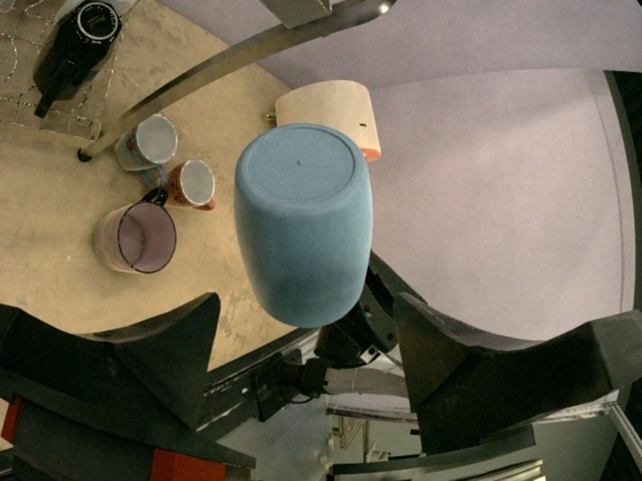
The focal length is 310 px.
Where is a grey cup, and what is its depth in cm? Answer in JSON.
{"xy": [152, 152], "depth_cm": 39.5}
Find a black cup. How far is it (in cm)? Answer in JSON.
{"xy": [77, 32], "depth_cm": 16.9}
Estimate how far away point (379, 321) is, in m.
0.23
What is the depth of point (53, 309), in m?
0.27
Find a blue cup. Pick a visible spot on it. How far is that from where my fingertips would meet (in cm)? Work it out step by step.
Where the fingertips would meet: at (304, 289), depth ≈ 14.3 cm
Blue cup: at (295, 199), depth ≈ 10.9 cm
Ahead = object depth - fingertip depth = 10.9 - 14.3 = -3.4 cm
Right of the fingertips ≈ -0.2 cm
Down from the fingertips ≈ -3.8 cm
Distance = √(ahead² + right² + down²) = √((-3.4)² + (-0.2)² + (-3.8)²) = 5.1 cm
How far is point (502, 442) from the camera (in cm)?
6.2
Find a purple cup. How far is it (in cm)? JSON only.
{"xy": [132, 248], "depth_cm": 38.8}
